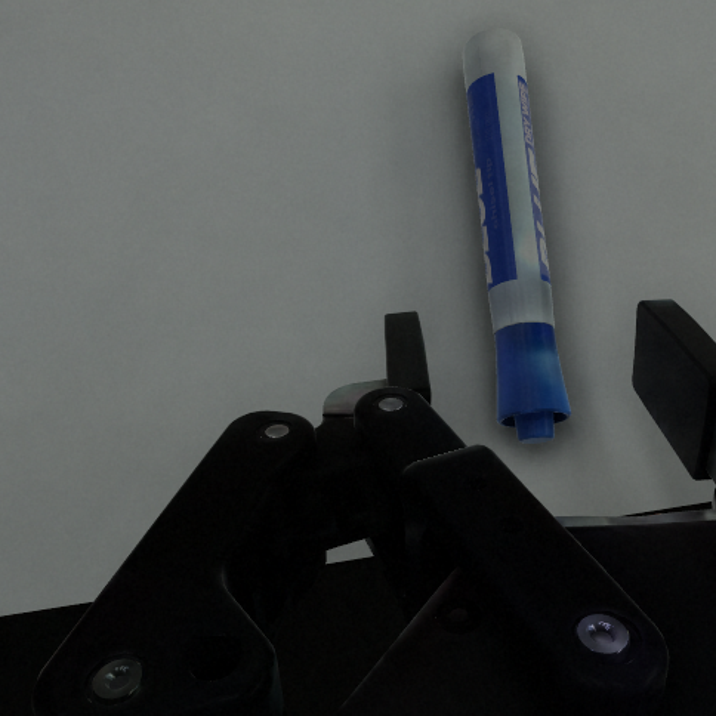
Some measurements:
Which of the spot at [259, 15] or the spot at [483, 213] is the shorter distance from the camera?
Answer: It's the spot at [483, 213].
Between the blue marker located at [515, 154] and the spot at [259, 15], how far is it?
Answer: About 10.2 centimetres.
distance from camera to the blue marker located at [515, 154]?
Answer: I'd estimate 21.1 centimetres.
